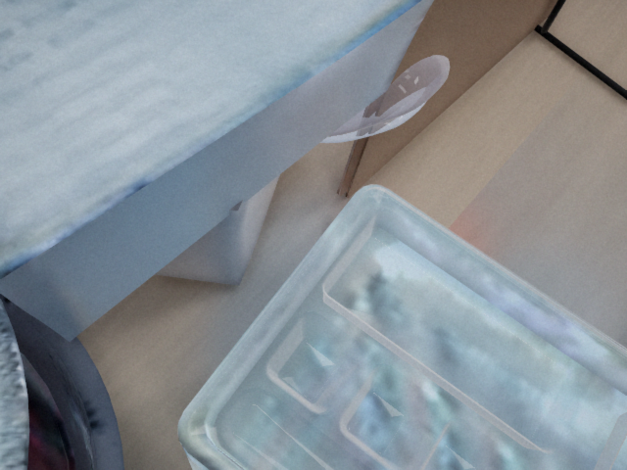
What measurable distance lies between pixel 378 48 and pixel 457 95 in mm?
258

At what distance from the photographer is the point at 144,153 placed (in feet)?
0.752

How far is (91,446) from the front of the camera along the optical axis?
0.313 m

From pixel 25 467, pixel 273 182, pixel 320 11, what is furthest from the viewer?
pixel 273 182

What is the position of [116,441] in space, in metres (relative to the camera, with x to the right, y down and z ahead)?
(-0.089, 0.093, 0.299)

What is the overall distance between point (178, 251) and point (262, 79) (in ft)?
0.341

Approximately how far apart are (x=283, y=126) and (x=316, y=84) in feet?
0.083

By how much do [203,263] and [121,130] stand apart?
0.183 m

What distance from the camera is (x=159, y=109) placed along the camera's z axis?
0.238m

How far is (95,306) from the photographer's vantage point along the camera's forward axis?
28.9 centimetres

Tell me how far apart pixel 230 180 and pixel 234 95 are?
5.1 cm

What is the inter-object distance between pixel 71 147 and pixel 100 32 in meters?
0.052

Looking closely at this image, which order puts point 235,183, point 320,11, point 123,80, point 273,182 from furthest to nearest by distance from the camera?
point 273,182 → point 235,183 → point 320,11 → point 123,80

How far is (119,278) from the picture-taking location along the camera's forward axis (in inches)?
11.13

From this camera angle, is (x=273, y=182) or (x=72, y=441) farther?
(x=273, y=182)

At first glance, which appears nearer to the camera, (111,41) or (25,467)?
(25,467)

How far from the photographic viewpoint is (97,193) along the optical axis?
0.725 feet

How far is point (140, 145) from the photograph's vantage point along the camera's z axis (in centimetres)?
23.0

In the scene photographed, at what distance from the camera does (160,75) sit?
0.244m

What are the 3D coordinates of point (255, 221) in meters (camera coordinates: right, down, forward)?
(-0.038, -0.009, 0.430)

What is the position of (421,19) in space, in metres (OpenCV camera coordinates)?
(0.048, -0.096, 0.294)

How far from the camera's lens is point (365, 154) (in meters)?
0.427

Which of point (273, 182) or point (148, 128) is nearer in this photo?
point (148, 128)
